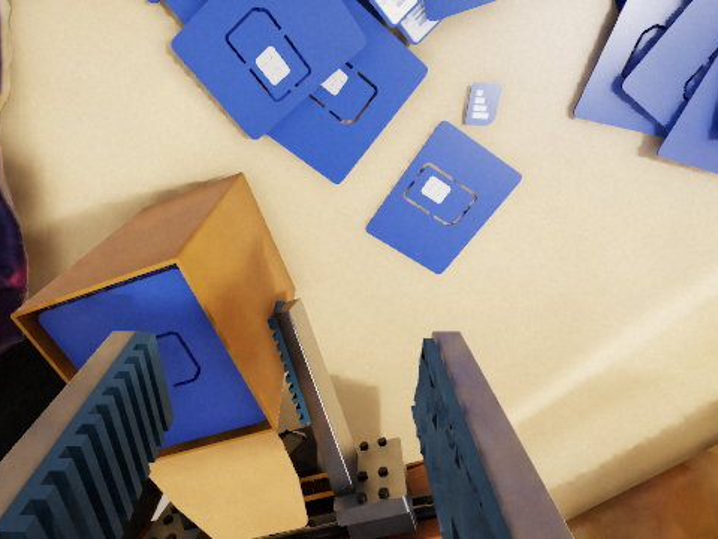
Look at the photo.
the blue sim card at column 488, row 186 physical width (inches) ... 2.2
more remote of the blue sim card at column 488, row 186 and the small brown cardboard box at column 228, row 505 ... blue sim card
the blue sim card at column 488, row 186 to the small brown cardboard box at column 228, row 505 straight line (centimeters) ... 15.7
